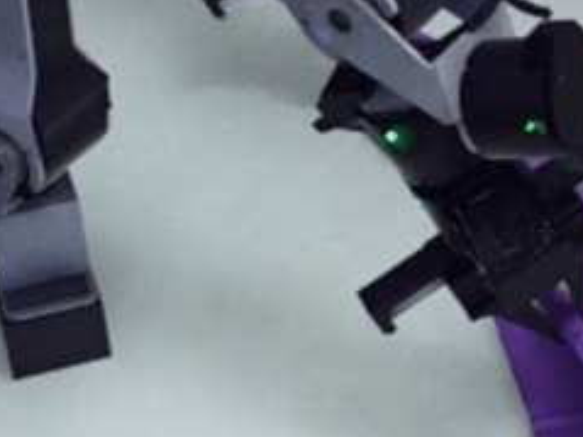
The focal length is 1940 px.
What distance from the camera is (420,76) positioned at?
89.0 centimetres

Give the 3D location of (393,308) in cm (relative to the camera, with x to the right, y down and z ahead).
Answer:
(5.3, 4.7, 101.2)

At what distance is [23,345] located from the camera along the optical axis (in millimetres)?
1155

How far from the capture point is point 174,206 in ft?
4.267

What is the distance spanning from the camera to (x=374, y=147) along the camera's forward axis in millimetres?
1336

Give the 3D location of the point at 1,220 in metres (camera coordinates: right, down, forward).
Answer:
(-0.171, 0.001, 1.134)

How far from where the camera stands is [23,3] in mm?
1043

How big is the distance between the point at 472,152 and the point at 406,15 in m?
0.085

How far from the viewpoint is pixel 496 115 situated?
0.888 metres

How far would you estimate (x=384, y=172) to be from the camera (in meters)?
1.312

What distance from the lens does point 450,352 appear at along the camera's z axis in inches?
45.61

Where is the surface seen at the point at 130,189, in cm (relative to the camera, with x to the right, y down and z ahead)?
(-11.0, -2.0, 132.1)

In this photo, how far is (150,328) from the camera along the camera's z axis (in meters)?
1.199
